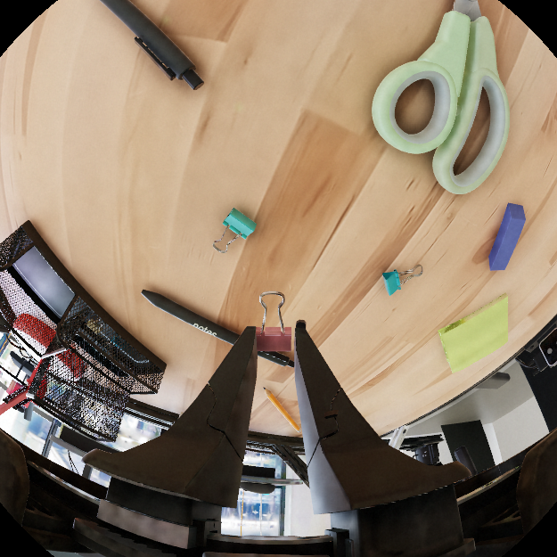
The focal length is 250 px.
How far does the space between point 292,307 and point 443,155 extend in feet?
0.440

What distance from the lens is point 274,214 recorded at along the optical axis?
0.416ft

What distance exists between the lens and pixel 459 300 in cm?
16.3

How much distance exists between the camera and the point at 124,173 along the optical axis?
110mm

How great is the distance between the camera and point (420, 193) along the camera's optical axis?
11.3 centimetres

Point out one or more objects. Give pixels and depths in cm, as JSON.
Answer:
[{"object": "black pen", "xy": [166, 53], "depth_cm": 6.5}, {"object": "blue eraser", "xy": [495, 258], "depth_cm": 12.5}, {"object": "green scissors", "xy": [452, 73], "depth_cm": 6.1}, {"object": "small pink binder clip", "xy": [265, 341], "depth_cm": 9.9}, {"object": "black mesh organizer", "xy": [42, 267], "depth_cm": 15.3}]

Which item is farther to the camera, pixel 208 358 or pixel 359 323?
pixel 208 358

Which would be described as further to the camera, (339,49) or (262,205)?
(262,205)

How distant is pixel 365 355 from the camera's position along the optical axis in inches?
8.25

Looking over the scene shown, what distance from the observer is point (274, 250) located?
0.142 metres

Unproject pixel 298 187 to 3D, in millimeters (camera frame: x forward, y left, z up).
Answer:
(117, -10, 45)

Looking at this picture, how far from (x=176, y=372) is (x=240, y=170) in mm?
234

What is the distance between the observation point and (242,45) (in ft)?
0.236

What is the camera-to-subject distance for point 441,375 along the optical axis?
0.809ft

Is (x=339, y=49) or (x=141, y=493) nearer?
(x=141, y=493)

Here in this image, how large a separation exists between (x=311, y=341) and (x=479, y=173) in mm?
122

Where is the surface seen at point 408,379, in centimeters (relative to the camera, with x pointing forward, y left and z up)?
(24.6, -15.4, -11.9)
